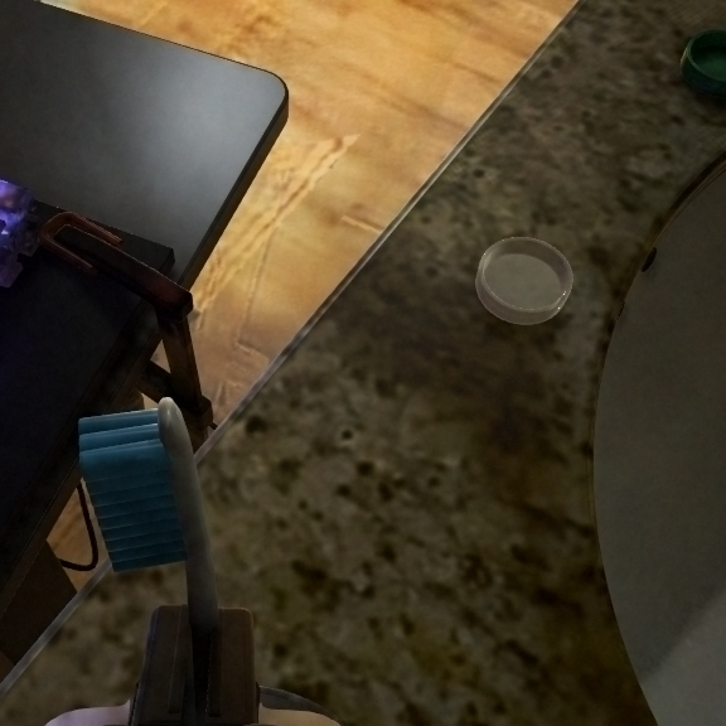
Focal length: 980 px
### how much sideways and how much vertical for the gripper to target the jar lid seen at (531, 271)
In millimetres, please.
123 right, 38 up

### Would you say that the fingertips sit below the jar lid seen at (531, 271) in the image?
yes

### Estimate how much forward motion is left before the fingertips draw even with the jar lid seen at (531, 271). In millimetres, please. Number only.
250

